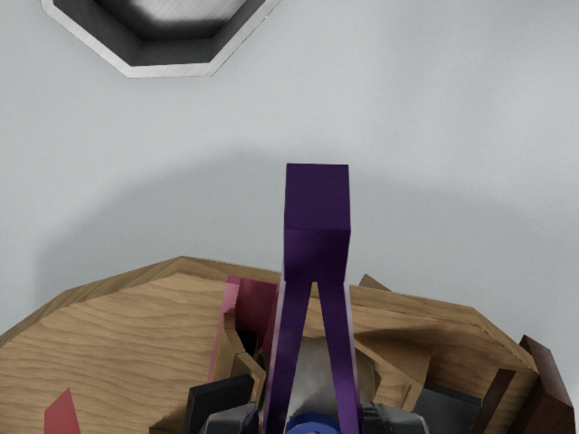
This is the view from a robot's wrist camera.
Query: Which is nearer in depth, the tweezers located at <307, 212> or the spot at <24, 397>?
A. the tweezers located at <307, 212>
B. the spot at <24, 397>
Result: A
Query: Looking at this photo, what's the depth of the spot at <58, 365>?
A. 9.1 in
B. 4.5 in
C. 2.3 in
Result: A
Query: depth from camera for the spot at <17, 417>
A. 37.5 in
B. 19.0 in
C. 9.6 in
Result: C
Query: Distance of the spot at <485, 391> relative to the tweezers located at <307, 212>?
A. 6.5 in
B. 14.2 in
Result: A
Query: Can you tell if the spot at <374, 317> is more than 12 in away from the camera?
A. No
B. Yes
Result: A
Query: Estimate the real-world distance between the spot at <24, 397> and the spot at <213, 359>.
A. 7.4 in
B. 2.7 in
C. 4.5 in
Result: B
Query: Camera-to-spot at <213, 359> range?
A. 6.0 in
B. 8.9 in
C. 4.0 in
Result: B
